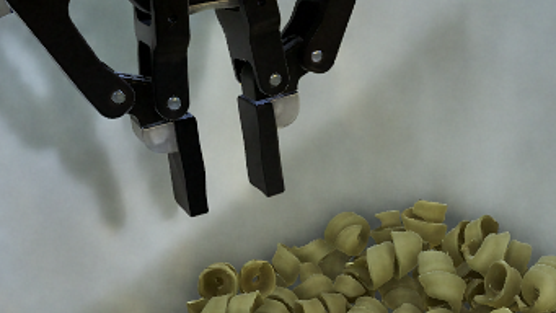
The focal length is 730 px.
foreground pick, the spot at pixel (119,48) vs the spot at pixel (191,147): The spot at pixel (191,147)
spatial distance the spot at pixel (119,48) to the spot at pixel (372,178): 13.9 centimeters
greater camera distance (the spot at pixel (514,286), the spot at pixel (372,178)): The spot at pixel (372,178)
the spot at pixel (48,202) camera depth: 29.5 centimeters
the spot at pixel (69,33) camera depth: 23.2 centimeters
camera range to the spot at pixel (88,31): 32.7 centimeters
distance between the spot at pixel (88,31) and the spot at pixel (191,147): 10.0 centimeters
